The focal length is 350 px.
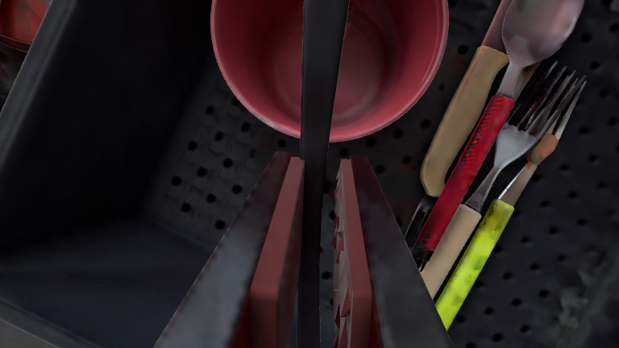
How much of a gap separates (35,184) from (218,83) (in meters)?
0.12

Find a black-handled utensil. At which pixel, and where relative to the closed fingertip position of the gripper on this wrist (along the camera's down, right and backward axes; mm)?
(325, 41), offset (-33, 1, 9)

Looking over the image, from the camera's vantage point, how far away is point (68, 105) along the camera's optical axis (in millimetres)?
146

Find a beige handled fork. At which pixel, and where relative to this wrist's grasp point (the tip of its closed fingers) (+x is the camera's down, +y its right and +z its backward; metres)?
(442, 262), offset (0.049, 0.082, -0.141)

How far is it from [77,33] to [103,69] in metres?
0.02

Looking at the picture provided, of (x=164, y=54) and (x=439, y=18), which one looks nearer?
(x=439, y=18)

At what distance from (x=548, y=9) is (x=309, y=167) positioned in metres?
0.22

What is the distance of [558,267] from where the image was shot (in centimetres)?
22.8

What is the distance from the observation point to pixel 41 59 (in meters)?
0.13

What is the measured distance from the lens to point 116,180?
0.20m

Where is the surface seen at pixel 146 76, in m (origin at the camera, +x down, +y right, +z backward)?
(-0.050, -0.084, -0.181)

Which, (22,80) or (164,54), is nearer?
(22,80)

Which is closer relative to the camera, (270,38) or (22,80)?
(22,80)

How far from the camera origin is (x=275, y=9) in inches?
8.19

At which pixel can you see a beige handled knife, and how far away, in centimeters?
(486, 56), 21.2 centimeters

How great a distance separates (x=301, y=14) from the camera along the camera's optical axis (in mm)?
222

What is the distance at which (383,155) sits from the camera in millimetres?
228

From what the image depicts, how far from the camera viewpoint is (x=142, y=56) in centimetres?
17.2

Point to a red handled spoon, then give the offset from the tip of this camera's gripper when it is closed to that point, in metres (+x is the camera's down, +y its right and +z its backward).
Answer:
(545, 21), offset (-0.099, 0.141, -0.134)

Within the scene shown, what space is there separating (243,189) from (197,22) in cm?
10.4

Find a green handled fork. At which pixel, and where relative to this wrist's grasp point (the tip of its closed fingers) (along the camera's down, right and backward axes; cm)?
(496, 226), offset (2.7, 11.4, -14.0)

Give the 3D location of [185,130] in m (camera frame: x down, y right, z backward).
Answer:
(-0.028, -0.082, -0.231)
